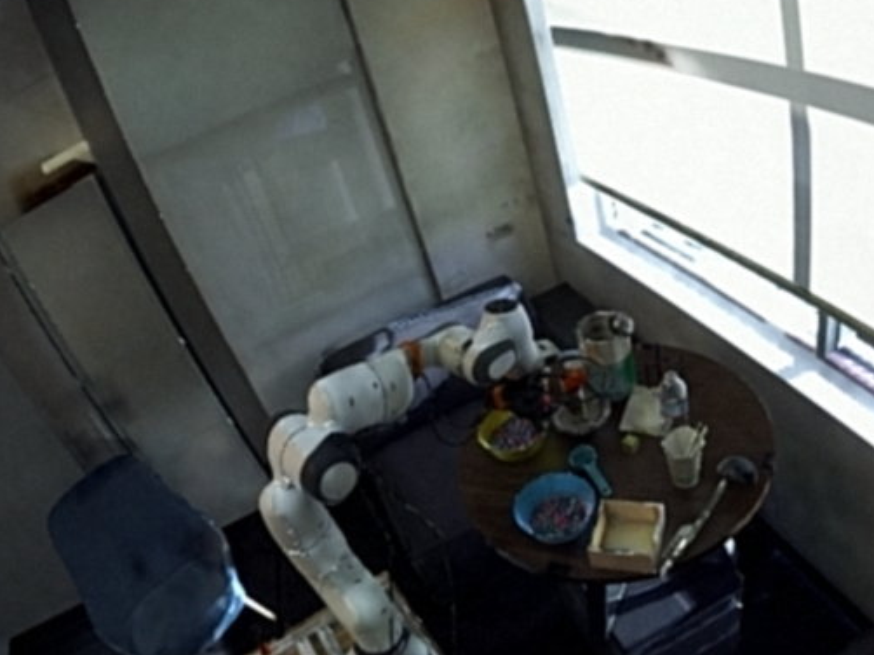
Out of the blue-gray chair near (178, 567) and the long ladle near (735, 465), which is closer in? the long ladle
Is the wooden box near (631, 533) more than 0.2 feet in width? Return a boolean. true
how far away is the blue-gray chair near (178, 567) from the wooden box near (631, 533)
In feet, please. ~7 feet
